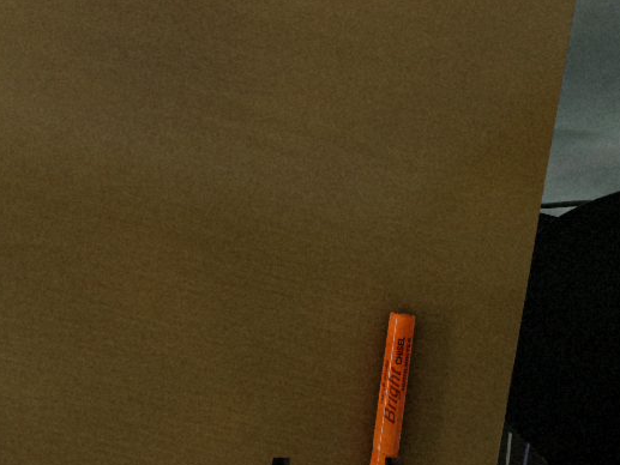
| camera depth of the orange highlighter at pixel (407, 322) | 224 millimetres |
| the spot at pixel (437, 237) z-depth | 249 millimetres |
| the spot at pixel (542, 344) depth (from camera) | 505 millimetres |
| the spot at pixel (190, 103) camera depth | 269 millimetres |
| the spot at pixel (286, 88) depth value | 269 millimetres |
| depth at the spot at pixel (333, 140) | 262 millimetres |
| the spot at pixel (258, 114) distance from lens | 266 millimetres |
